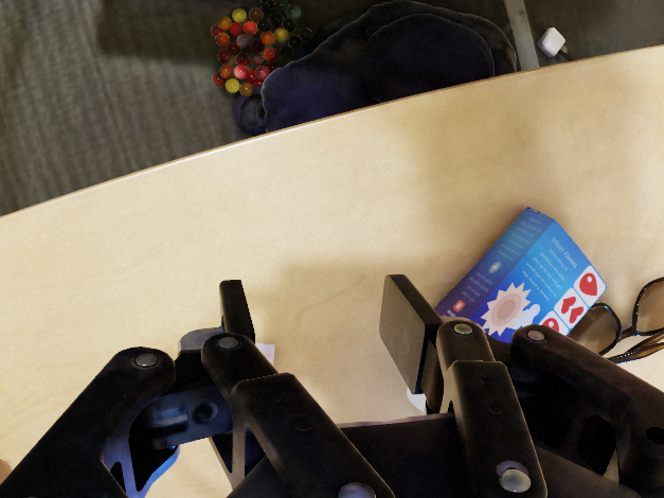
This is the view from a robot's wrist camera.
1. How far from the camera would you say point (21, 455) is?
37.6cm
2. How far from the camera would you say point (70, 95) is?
99.3cm
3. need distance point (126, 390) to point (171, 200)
25.9cm
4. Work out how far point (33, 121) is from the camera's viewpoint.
99.3cm
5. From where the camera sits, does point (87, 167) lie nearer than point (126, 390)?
no
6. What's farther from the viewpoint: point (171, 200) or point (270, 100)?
point (270, 100)
